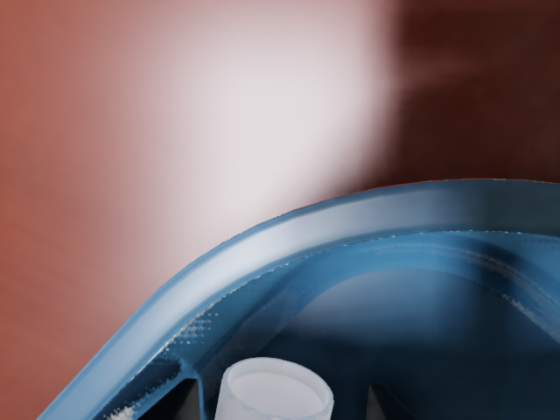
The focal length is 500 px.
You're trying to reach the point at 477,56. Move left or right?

right

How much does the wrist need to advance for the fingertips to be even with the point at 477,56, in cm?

1.9 cm

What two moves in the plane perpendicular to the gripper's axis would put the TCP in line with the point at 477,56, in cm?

right 3.9 cm, up 7.3 cm

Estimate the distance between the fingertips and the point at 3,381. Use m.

0.078 m

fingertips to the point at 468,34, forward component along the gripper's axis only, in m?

0.020 m

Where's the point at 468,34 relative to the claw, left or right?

right

